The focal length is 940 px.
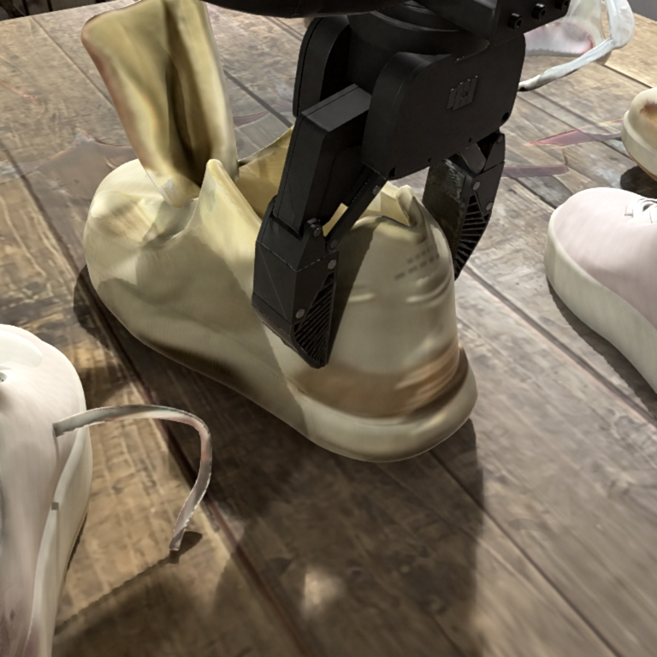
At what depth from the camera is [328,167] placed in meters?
0.351

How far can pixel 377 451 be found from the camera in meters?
0.438

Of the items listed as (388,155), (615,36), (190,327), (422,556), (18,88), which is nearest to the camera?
(388,155)

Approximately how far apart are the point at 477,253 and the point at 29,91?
1.468ft

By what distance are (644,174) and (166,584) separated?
0.464m

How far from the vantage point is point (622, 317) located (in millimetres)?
507

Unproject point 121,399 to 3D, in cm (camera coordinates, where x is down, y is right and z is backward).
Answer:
(3.8, -11.0, -49.7)

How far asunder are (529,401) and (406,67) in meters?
0.221

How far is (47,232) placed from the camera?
633mm

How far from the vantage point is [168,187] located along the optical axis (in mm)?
510

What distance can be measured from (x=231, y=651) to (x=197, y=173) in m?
0.261

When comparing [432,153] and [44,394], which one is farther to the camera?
[44,394]

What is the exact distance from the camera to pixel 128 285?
529 mm

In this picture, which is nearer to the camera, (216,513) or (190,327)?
(216,513)

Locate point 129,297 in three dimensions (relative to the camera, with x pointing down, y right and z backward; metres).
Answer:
(-0.018, -0.112, -0.526)

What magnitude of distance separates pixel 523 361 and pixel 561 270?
7.0 cm

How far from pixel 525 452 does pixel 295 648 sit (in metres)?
0.154

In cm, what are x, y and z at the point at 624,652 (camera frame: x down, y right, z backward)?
(12.9, 11.7, -37.2)

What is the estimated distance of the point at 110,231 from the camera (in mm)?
538

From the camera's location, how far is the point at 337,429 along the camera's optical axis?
0.442m

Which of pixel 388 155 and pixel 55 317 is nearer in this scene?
pixel 388 155

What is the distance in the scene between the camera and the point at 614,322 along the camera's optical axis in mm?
515

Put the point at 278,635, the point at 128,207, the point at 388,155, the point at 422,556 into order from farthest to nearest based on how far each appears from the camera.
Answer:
the point at 128,207
the point at 422,556
the point at 278,635
the point at 388,155
